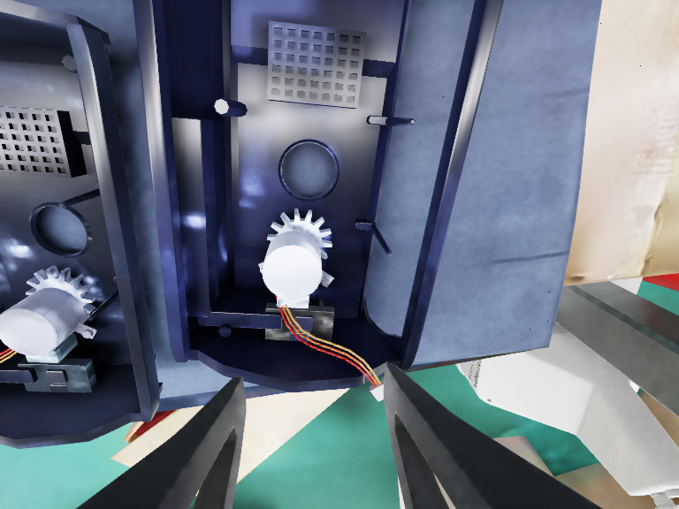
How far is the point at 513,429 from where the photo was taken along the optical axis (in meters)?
1.51

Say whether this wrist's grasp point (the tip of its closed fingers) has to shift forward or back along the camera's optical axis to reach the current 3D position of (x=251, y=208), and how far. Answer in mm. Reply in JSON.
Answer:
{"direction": "forward", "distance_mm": 67}

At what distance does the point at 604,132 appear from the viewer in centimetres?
32.7

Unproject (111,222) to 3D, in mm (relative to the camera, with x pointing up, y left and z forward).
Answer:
(13, 91, 125)

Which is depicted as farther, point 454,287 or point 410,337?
point 454,287

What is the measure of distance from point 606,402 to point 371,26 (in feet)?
3.16

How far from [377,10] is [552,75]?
0.10 m

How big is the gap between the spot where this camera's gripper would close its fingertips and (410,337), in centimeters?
6.6

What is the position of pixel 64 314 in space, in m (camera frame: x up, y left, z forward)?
(-0.032, 0.147, 0.166)

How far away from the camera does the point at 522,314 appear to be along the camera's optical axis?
0.23 m

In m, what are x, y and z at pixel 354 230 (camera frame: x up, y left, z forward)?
(0.014, -0.008, 0.186)

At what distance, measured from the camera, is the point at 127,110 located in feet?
0.53

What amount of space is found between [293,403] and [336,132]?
937 millimetres

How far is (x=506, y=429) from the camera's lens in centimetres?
150.8

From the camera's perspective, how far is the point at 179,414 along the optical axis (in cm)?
92.4

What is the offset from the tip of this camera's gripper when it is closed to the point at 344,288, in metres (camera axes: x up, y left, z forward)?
(0.023, -0.011, 0.087)

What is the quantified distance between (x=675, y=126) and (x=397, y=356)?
0.38m

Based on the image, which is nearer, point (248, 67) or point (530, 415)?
point (248, 67)

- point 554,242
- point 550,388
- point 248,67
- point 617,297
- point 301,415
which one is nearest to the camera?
point 248,67

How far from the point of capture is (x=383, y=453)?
1.50 m

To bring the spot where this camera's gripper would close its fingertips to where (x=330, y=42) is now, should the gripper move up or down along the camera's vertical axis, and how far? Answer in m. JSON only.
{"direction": "up", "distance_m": 0.134}

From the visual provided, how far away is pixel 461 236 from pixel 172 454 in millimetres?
186

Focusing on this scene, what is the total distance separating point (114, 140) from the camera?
119mm

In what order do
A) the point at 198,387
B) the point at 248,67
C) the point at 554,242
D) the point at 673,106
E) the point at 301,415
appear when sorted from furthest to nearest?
1. the point at 301,415
2. the point at 673,106
3. the point at 198,387
4. the point at 554,242
5. the point at 248,67

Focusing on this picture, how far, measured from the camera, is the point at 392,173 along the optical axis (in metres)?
0.19

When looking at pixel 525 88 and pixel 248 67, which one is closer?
pixel 248 67

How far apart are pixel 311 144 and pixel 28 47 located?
0.424 feet
